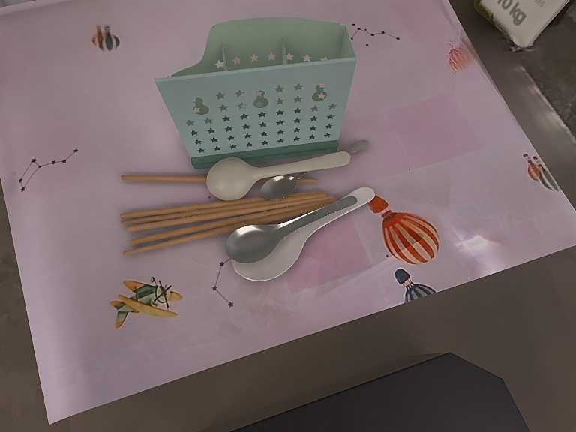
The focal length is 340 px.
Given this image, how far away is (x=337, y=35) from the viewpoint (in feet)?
1.113

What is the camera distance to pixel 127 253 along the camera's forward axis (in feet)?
1.253

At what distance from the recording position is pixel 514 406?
0.528 m

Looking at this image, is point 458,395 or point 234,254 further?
point 458,395

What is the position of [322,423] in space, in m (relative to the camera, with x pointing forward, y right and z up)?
(0.519, 0.052, -0.319)

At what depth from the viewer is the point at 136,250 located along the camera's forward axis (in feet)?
1.254

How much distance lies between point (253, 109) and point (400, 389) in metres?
0.481

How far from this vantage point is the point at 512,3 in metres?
1.130

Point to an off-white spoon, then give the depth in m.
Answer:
[232, 176], 0.396 m

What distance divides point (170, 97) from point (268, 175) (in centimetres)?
14.1

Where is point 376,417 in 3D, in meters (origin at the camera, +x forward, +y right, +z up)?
(0.522, 0.138, -0.312)

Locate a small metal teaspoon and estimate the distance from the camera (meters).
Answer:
[279,190], 0.414 meters

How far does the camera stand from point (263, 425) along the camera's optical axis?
51.7cm

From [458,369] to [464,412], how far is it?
0.061m

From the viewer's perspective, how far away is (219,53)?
1.166 feet

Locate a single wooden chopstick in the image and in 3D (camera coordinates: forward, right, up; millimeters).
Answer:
(160, 179), at (420, -158, 45)

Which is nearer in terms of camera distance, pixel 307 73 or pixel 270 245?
pixel 307 73

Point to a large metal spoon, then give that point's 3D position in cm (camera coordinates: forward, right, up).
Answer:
(254, 238), at (38.6, -3.8, -2.6)

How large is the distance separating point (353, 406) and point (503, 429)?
22.9cm

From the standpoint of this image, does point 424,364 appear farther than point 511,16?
No

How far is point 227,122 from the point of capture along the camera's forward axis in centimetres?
36.3
